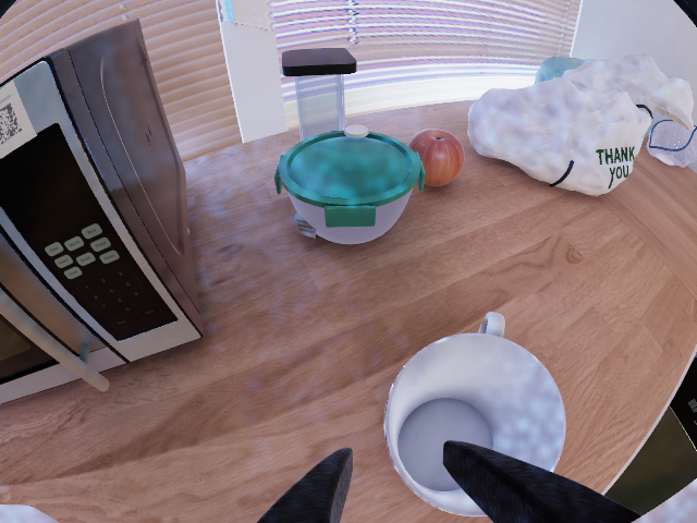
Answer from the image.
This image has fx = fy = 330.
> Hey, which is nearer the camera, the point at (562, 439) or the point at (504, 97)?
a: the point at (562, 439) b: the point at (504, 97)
a
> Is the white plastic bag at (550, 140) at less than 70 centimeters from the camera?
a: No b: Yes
b
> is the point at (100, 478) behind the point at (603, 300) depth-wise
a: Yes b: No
b
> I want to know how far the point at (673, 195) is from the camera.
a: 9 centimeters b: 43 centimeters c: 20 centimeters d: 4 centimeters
b
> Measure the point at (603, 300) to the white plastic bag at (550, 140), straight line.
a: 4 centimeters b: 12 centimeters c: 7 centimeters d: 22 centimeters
d
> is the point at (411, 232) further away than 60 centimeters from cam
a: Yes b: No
b
